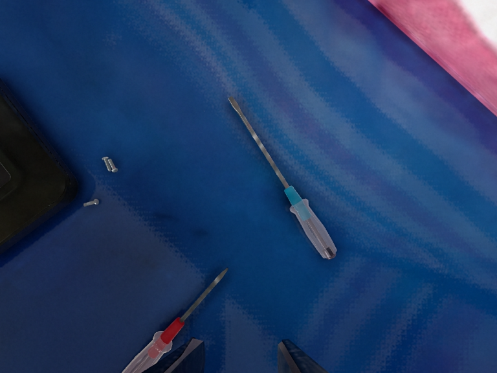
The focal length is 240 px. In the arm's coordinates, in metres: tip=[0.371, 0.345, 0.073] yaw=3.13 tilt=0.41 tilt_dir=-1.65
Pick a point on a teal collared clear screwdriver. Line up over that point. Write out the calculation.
Teal collared clear screwdriver: pixel (308, 215)
Spot straight below the gripper: (240, 273)
Gap right in the image ≈ 0.046 m
Gap up in the image ≈ 0.041 m
Image right, in the arm's axes = (cos(yaw), sin(yaw)) = (cos(3.13), sin(3.13)) = (-1.000, 0.012)
Image up, in the arm's axes = (-sin(yaw), cos(yaw)) = (-0.012, -1.000)
Move = gap right × image right + gap up × image up = 0.046 × (-1.000, 0.012) + 0.041 × (-0.012, -1.000) = (-0.046, -0.040) m
New position = tip + move = (0.371, 0.345) + (-0.046, -0.040) = (0.325, 0.305) m
Distance to move = √((-0.046)² + (-0.040)²) = 0.061 m
Lined up before moving (within 0.02 m)? 0.061 ≥ 0.02, so no
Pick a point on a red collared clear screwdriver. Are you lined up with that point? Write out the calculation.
Red collared clear screwdriver: pixel (144, 362)
Spot straight below the gripper: (240, 273)
Gap right in the image ≈ -0.059 m
Gap up in the image ≈ -0.051 m
Image right, in the arm's axes = (cos(yaw), sin(yaw)) = (cos(3.13), sin(3.13)) = (-1.000, 0.012)
Image up, in the arm's axes = (-sin(yaw), cos(yaw)) = (-0.012, -1.000)
Move = gap right × image right + gap up × image up = -0.059 × (-1.000, 0.012) + (-0.051) × (-0.012, -1.000) = (0.060, 0.050) m
New position = tip + move = (0.371, 0.345) + (0.060, 0.050) = (0.431, 0.395) m
Distance to move = √(0.060² + 0.050²) = 0.078 m
Lined up (within 0.02 m)? 0.078 ≥ 0.02, so no
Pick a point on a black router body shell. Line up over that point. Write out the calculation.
Black router body shell: pixel (19, 232)
Spot straight below the gripper: (240, 273)
Gap right in the image ≈ -0.138 m
Gap up in the image ≈ 0.030 m
Image right, in the arm's axes = (cos(yaw), sin(yaw)) = (cos(3.13), sin(3.13)) = (-1.000, 0.012)
Image up, in the arm's axes = (-sin(yaw), cos(yaw)) = (-0.012, -1.000)
Move = gap right × image right + gap up × image up = -0.138 × (-1.000, 0.012) + 0.030 × (-0.012, -1.000) = (0.138, -0.032) m
New position = tip + move = (0.371, 0.345) + (0.138, -0.032) = (0.509, 0.313) m
Distance to move = √(0.138² + (-0.032)²) = 0.142 m
Lined up before moving (within 0.02 m)? 0.142 ≥ 0.02, so no
